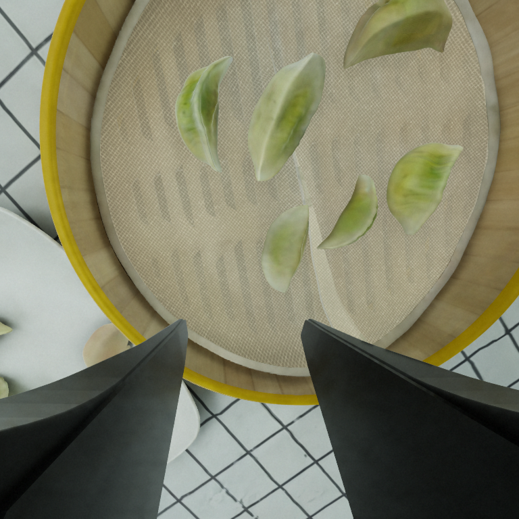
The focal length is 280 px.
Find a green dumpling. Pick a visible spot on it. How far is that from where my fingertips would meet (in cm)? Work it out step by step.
Where the fingertips would meet: at (245, 327), depth ≈ 11.5 cm
Green dumpling: at (279, 250), depth ≈ 16.7 cm
Ahead = object depth − fingertip depth = 16.7 − 11.5 = 5.2 cm
Right of the fingertips ≈ 2.4 cm
Down from the fingertips ≈ -3.3 cm
Total distance = √(ahead² + right² + down²) = √(5.2² + 2.4² + (-3.3)²) = 6.6 cm
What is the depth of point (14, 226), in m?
0.180
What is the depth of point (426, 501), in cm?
4.8
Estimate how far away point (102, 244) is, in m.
0.165
